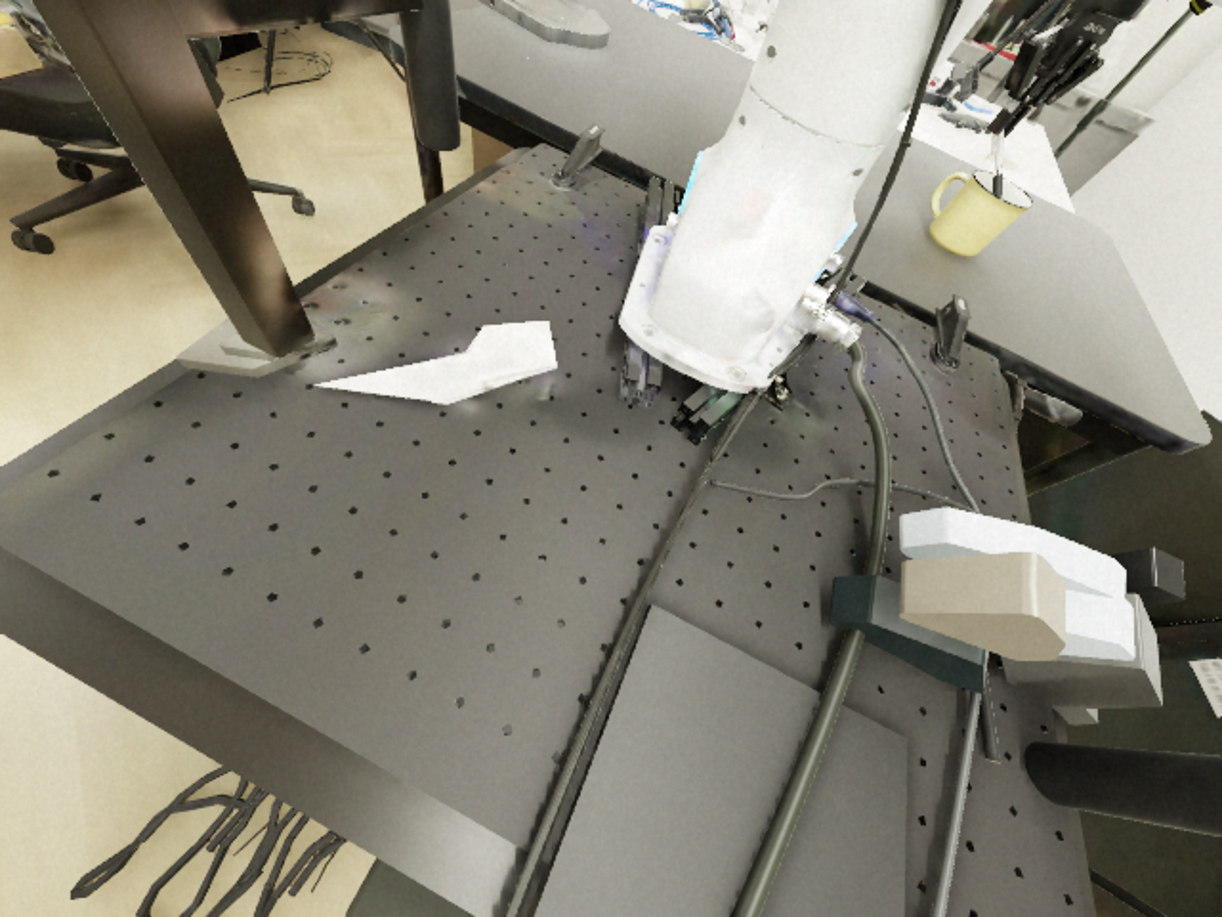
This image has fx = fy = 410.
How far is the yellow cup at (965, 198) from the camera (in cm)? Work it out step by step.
Physical span ≈ 12.4 cm
Endpoints: (947, 177), (996, 235)
Apparent span = sqrt((996 - 947)^2 + (235 - 177)^2) = 76 px
Distance = focal length * physical span / apparent span = 410 * 12.4 / 76 = 66.9 cm
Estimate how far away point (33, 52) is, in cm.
83.8
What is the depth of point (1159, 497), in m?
0.965
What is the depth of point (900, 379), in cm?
45.1
